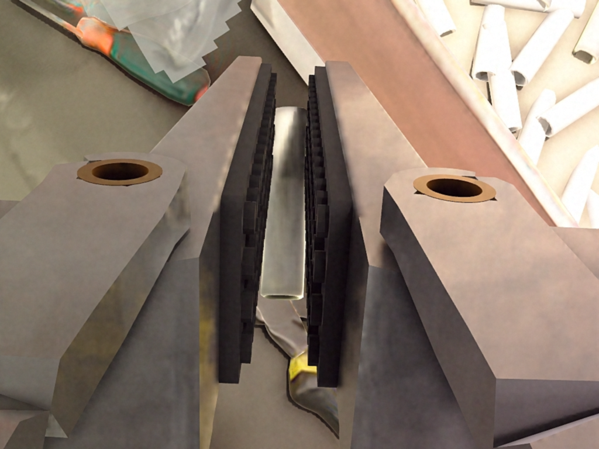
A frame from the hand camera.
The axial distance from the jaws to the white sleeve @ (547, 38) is 7.5cm.
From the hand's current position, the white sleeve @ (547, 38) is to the right.
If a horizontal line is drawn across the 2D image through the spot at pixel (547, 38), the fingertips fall below it.
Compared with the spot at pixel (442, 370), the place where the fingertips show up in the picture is higher.
